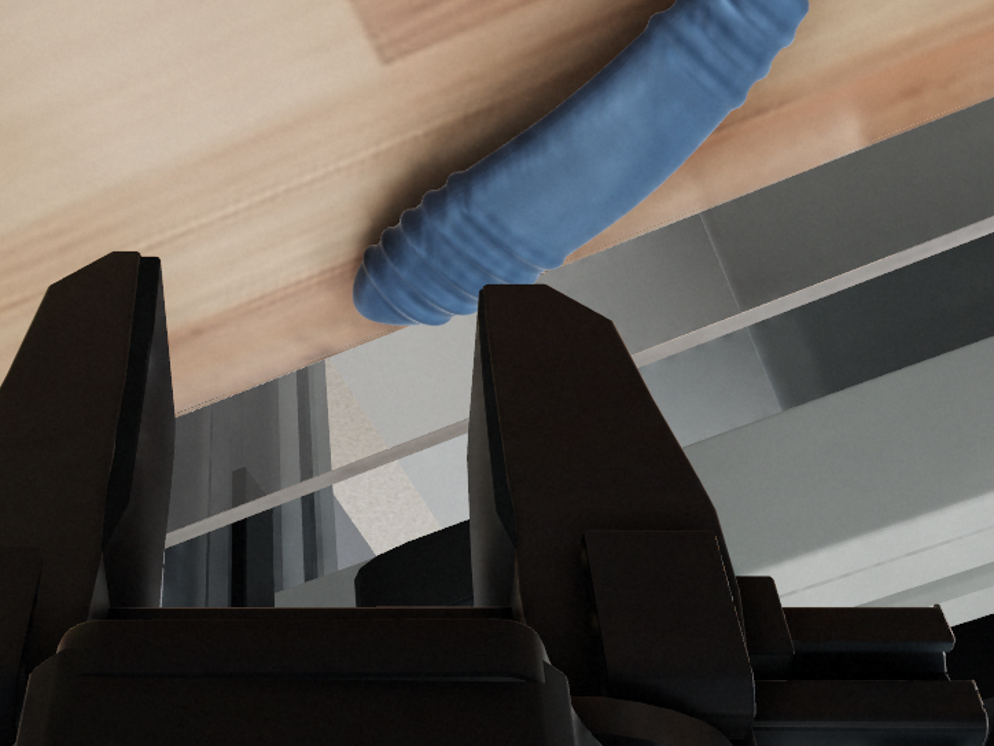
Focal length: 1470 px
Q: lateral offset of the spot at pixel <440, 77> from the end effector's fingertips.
I'd say 1.6 centimeters to the right.

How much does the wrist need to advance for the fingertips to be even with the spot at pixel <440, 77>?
That'd be 7.4 centimeters.

